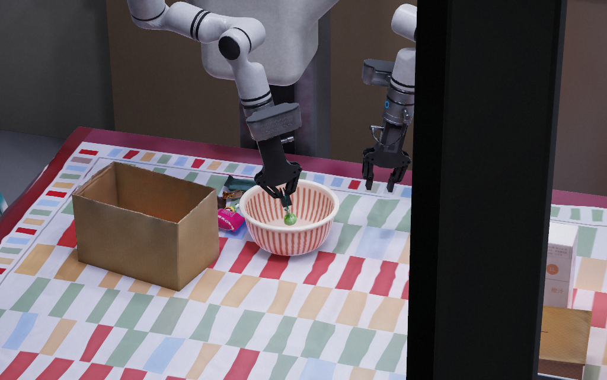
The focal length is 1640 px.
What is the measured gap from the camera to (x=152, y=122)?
4.438m

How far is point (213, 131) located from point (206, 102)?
0.285 feet

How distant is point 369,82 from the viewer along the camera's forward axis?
307.2cm

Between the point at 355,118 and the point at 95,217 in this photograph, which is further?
the point at 355,118

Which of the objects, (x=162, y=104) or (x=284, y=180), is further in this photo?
(x=162, y=104)

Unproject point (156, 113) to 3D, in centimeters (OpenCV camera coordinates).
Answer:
(-39.6, -20.7, 441.9)

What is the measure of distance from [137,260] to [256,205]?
0.947 feet

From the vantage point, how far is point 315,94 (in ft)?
11.324

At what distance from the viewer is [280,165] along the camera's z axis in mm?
3051

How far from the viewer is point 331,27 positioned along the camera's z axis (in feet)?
13.572

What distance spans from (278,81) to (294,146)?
0.301m

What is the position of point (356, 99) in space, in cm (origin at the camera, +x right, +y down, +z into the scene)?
(13.7, -23.3, 421.8)

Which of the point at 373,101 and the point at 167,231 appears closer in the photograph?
the point at 167,231

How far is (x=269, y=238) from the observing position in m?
3.091

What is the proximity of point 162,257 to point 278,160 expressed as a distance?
0.281 metres

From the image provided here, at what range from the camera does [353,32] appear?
412.6cm

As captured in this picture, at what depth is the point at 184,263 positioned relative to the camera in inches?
118.77
